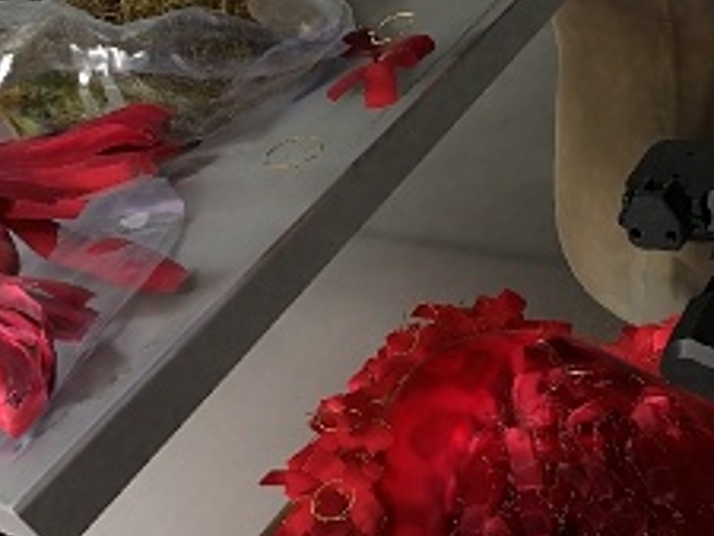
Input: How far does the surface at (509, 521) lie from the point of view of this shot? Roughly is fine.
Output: around 44 cm
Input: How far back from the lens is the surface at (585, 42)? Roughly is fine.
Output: around 87 cm
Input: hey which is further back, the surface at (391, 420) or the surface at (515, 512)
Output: the surface at (391, 420)
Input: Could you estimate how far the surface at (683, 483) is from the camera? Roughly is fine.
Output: around 44 cm
